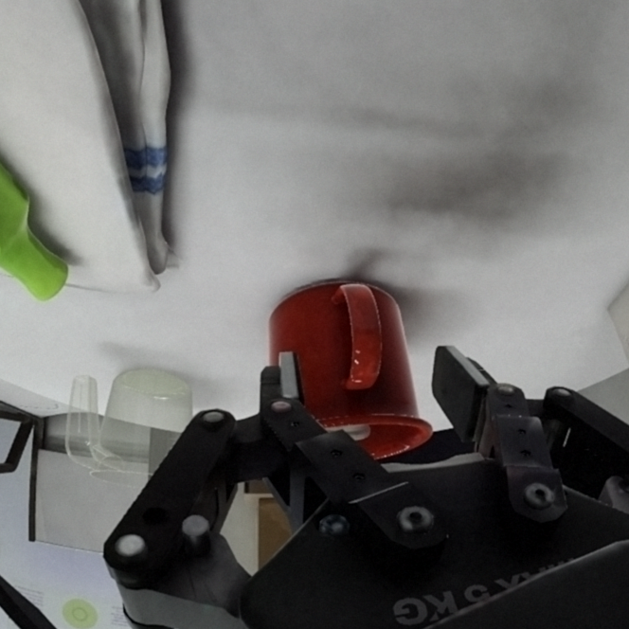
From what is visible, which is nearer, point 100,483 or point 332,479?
point 332,479

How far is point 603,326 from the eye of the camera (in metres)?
0.333

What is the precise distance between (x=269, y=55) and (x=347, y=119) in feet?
0.127

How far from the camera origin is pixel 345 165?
0.168 meters

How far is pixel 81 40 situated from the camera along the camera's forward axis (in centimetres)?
8.3

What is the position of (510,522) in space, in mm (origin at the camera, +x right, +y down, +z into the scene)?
(38, 40, 72)

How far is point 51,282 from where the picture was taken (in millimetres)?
156

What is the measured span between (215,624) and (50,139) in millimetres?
139

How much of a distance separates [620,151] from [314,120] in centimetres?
15.2

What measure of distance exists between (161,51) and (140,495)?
11.8 cm

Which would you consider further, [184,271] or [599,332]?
[599,332]

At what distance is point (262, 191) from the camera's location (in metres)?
0.176

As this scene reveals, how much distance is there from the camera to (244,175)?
0.167 m

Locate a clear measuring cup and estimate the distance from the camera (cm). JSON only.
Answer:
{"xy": [118, 456], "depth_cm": 27.1}

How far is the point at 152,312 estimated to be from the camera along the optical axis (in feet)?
0.821

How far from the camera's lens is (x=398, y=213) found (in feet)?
0.638

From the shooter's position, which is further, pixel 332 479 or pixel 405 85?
pixel 405 85

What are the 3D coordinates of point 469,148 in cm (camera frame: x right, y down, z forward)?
(6.6, -6.6, 16.4)
